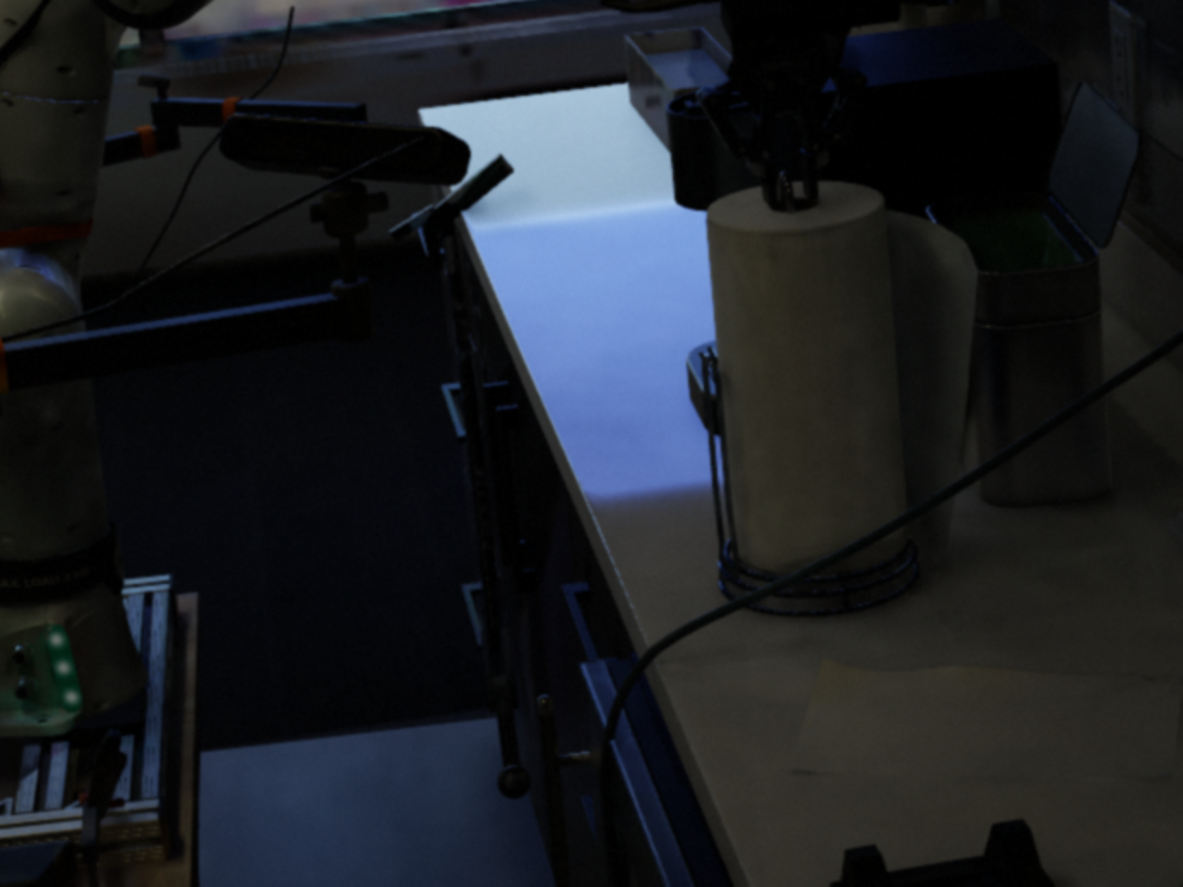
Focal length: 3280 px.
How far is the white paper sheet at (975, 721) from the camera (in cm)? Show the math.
Real size ~ 27.5 cm
Opposite edges: (806, 714), (1177, 730)
Apparent size = sqrt((1177 - 806)**2 + (730 - 714)**2) = 371 px
Depth = focal length * real size / apparent size = 3280 * 27.5 / 371 = 243.1 cm
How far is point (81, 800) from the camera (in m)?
2.55
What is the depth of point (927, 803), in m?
2.31
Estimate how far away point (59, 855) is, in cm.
250.7
